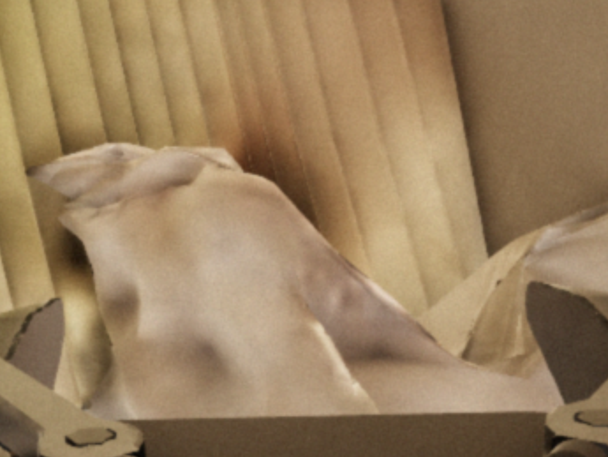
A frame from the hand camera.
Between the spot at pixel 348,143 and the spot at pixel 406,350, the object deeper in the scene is the spot at pixel 348,143.
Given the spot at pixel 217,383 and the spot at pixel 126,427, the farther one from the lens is the spot at pixel 217,383.
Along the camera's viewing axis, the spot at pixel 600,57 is 13.7 in out.
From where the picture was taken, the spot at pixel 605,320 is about 7.3 in away.
